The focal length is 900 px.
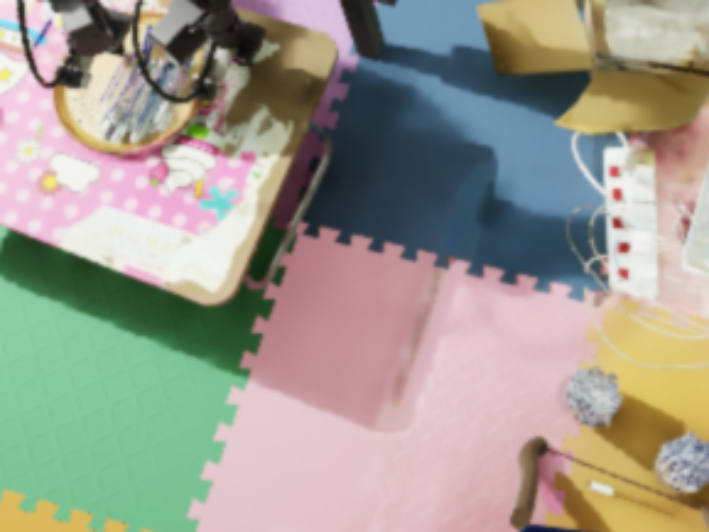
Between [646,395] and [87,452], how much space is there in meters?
1.01

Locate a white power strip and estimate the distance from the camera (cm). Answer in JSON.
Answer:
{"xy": [639, 182], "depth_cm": 164.5}

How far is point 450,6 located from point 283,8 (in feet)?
1.17

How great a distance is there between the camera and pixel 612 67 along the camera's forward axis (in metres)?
1.64

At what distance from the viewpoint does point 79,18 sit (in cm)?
136.5

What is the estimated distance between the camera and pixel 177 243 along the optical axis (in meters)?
1.50

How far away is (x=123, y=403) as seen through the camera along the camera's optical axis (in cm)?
174.9

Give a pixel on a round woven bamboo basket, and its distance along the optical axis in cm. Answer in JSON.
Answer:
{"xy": [60, 104], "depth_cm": 159.9}

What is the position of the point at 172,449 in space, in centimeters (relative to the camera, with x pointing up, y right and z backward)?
(-32.3, -31.4, -170.9)

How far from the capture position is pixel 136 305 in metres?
1.80

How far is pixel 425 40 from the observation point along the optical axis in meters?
1.85

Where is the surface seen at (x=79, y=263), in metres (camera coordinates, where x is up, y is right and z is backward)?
(0.011, -0.519, -1.842)

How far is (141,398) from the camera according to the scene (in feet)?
5.73

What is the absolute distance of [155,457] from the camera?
171.1 cm

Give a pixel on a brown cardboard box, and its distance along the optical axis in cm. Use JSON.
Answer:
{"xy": [540, 28], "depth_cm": 165.0}
